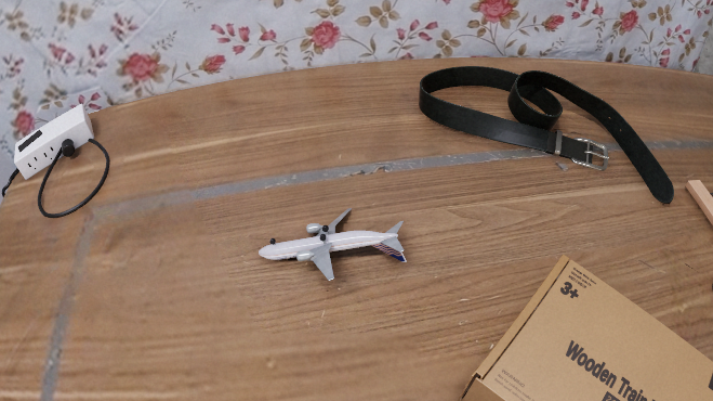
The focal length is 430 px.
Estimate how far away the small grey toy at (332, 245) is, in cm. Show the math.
Actual span ≈ 12.5 cm
Endpoints: (275, 260), (398, 230)
Span in the image = √((398 - 275)² + (260 - 230)²) = 127 px
Distance = focal length · actual span / span in the image = 430 · 12.5 / 127 = 42.3 cm
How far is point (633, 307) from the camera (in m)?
0.313
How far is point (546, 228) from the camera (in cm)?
44.5
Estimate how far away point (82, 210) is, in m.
0.465
